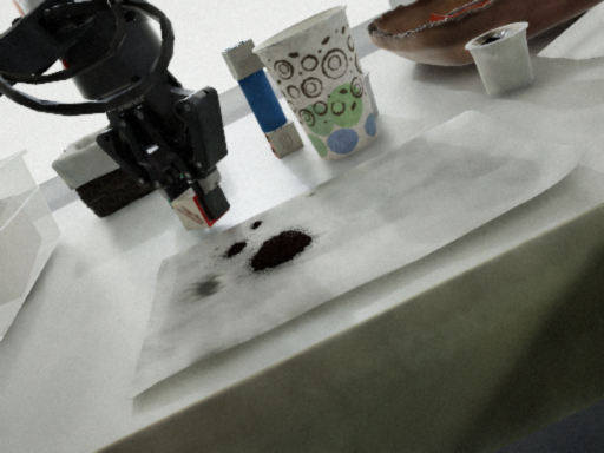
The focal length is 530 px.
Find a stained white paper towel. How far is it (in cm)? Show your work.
Location: (207, 301)
Opposite edges: (145, 330), (537, 138)
Size in the image = sqrt((537 - 145)^2 + (330 - 138)^2) = 436 px
Real size: about 27.7 cm
Distance from the camera = focal length * real size / size in the image = 530 * 27.7 / 436 = 33.7 cm
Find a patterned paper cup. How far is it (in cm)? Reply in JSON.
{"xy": [319, 89], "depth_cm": 44.4}
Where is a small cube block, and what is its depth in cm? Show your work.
Location: (191, 217)
Opposite edges: (186, 190), (212, 225)
Size in the image = sqrt((212 - 186)^2 + (225 - 190)^2) = 44 px
Real size: about 3.9 cm
Distance from the camera = focal length * real size / size in the image = 530 * 3.9 / 44 = 47.0 cm
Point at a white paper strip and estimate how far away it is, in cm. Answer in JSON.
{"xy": [591, 45], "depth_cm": 34.4}
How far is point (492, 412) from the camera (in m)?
0.293
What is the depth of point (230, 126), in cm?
83.6
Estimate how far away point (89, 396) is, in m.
0.310
